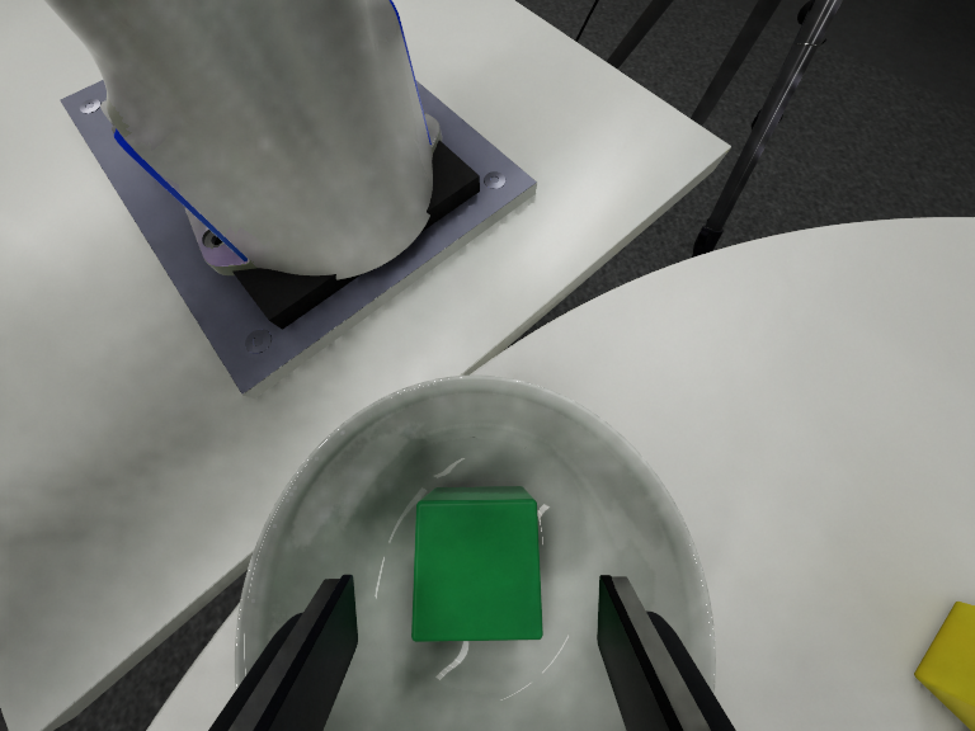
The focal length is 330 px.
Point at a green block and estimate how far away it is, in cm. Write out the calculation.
Position in the image: (462, 555)
Edges: (413, 564), (539, 562)
Size in the image = √((539 − 413)² + (564 − 562)²) = 126 px
Actual size ≈ 4.9 cm
Depth = focal length × actual size ÷ size in the image = 330 × 4.9 ÷ 126 = 12.8 cm
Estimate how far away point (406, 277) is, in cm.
22.4
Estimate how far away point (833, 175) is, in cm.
120.0
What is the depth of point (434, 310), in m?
0.23
